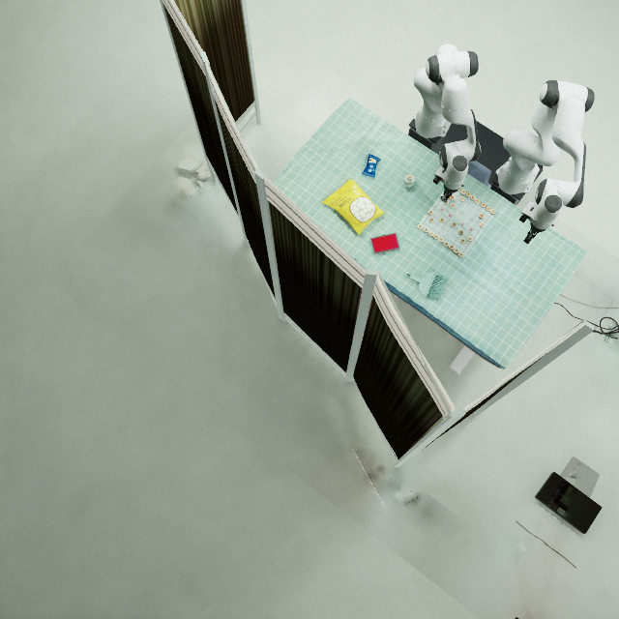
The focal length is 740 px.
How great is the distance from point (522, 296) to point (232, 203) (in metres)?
1.618

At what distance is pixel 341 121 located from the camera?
373.2cm

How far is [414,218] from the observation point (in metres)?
3.574

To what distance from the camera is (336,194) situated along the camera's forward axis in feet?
11.811

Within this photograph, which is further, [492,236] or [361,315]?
[492,236]

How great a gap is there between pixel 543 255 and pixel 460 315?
19.80 inches

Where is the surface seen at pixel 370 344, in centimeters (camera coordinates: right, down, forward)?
(24.9, 14.3, 300.3)

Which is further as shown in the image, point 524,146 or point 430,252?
point 430,252

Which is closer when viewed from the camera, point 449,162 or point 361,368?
point 449,162

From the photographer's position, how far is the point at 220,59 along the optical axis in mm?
3665

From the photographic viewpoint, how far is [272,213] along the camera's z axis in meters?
2.760

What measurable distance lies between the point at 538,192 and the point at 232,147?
1.238m

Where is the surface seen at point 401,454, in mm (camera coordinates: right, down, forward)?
(442, 692, 3544)

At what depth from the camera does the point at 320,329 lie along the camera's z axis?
11.801 ft

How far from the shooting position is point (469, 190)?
11.861ft

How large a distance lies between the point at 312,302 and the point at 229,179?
0.816 meters

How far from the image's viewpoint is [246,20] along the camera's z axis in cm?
364.6

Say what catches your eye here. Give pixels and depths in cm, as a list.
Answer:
- folding screen (379, 336): 275.4 cm
- xiangqi board (464, 222): 356.4 cm
- red box (389, 241): 352.7 cm
